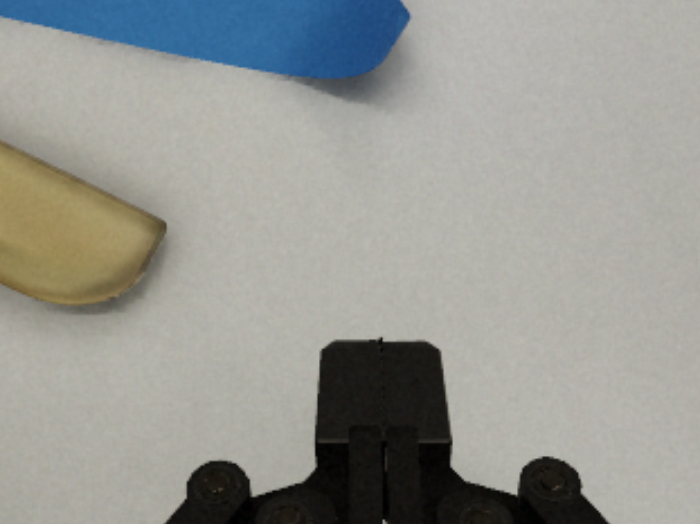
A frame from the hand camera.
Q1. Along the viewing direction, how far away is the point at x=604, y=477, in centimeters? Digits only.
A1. 25

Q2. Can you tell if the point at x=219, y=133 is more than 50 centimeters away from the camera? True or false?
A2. false

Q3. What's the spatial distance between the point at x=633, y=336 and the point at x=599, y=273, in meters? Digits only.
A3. 0.02

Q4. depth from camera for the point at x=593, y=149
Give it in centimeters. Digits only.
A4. 25

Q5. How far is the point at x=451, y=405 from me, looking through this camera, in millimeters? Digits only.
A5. 249

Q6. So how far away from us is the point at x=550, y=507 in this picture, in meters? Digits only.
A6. 0.12

